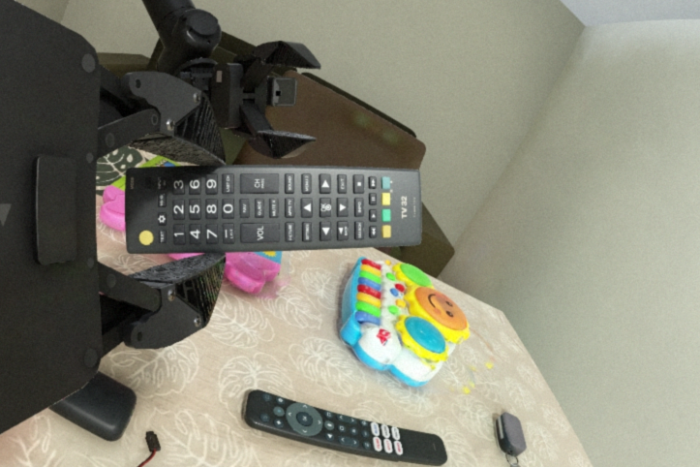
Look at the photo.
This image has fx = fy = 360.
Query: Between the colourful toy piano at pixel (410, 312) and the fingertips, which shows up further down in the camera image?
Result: the colourful toy piano at pixel (410, 312)
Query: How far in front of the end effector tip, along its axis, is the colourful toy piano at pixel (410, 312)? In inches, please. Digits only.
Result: 11.0
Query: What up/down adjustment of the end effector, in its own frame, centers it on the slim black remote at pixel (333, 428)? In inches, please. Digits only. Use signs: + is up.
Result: -7.4
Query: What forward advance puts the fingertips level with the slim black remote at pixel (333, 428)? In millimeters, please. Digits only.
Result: 79
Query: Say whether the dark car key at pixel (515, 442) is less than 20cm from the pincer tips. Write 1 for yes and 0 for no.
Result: 0
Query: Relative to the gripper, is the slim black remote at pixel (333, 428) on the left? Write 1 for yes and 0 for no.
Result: 0
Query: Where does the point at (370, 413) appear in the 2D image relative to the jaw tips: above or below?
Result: below
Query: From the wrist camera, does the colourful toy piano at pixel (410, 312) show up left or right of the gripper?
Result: right
